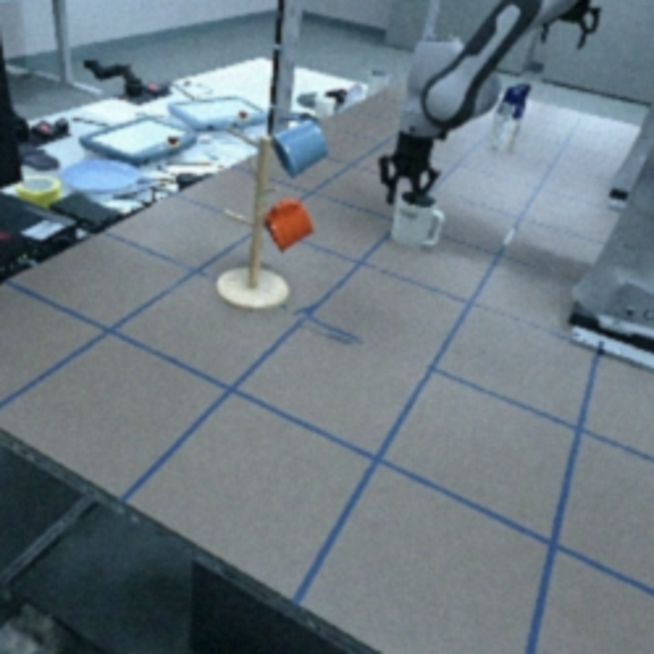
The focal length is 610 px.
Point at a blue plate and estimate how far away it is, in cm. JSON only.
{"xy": [109, 182], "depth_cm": 161.6}
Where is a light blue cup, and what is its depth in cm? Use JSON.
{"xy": [308, 140], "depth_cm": 95.3}
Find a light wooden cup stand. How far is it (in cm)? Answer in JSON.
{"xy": [258, 287], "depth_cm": 112.2}
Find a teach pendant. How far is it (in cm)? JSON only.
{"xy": [135, 137], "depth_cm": 179.7}
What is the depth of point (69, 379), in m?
0.890
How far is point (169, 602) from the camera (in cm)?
136.7
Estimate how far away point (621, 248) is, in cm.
105.9
